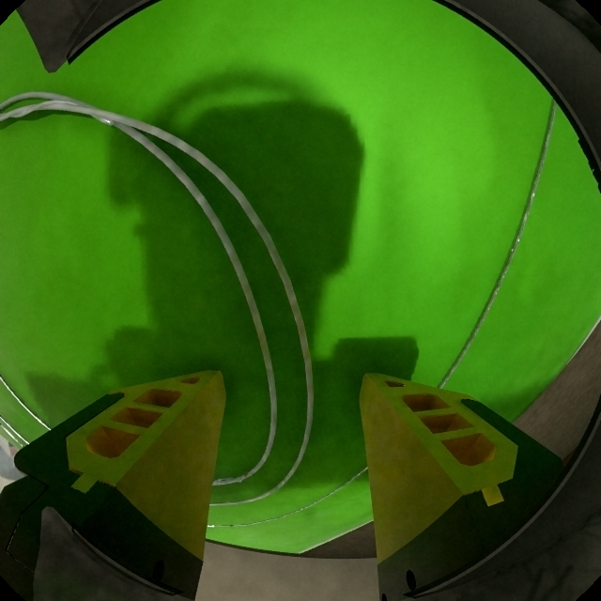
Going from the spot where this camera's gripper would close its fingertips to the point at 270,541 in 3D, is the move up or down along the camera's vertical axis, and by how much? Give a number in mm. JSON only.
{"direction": "down", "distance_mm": 208}

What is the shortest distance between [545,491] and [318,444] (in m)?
0.10

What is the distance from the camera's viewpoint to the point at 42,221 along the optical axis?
6.6 cm

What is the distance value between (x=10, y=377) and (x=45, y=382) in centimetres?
4.4

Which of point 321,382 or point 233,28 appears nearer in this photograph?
point 233,28

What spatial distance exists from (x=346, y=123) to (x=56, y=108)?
0.08 meters

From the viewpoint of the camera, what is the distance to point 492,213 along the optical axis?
0.234 ft

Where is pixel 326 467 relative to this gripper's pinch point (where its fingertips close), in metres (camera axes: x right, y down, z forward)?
(0.016, 0.057, 0.034)

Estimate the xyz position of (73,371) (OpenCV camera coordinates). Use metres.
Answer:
(-0.104, 0.033, 0.097)

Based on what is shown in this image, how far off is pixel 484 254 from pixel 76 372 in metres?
0.17

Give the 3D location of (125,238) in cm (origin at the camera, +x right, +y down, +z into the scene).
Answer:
(-5.3, -1.9, 7.2)

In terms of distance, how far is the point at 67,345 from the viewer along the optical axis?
0.09 m

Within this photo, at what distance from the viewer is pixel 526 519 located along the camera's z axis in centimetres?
0.8

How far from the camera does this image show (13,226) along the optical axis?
0.214 feet

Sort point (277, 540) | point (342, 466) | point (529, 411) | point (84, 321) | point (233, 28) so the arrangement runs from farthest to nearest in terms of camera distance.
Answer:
point (529, 411) → point (277, 540) → point (342, 466) → point (84, 321) → point (233, 28)

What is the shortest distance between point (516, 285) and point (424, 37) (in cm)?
8.9

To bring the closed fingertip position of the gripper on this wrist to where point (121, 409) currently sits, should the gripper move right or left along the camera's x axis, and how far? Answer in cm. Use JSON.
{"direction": "left", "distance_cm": 4.1}

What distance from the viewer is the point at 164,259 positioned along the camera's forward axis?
76mm

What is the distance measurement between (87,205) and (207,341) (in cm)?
6.0

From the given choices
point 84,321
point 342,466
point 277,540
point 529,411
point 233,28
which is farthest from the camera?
point 529,411

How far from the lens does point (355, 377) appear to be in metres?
0.10

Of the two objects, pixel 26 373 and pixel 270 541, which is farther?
pixel 270 541

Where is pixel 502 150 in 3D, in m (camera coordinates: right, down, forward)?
(0.062, -0.046, 0.062)

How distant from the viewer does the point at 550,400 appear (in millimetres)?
958

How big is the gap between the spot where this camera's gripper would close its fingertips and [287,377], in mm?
4

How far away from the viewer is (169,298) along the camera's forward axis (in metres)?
0.08

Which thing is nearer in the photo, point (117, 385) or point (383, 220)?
point (383, 220)
